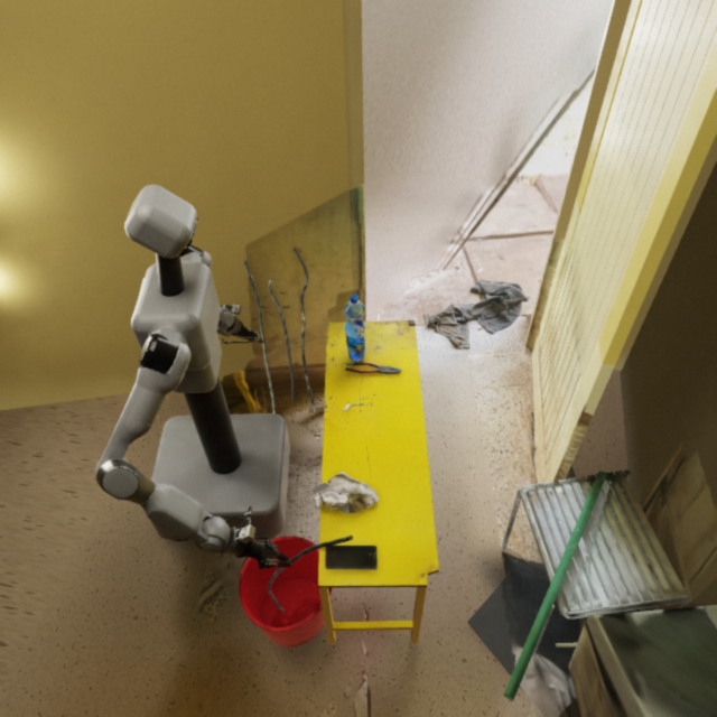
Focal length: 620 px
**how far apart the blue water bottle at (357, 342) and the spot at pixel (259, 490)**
0.69 m

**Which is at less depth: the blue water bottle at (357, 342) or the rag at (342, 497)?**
the rag

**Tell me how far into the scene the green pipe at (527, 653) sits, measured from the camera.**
1.75 m

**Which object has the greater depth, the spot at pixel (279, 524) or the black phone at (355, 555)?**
the spot at pixel (279, 524)

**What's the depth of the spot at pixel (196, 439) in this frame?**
2.56 m

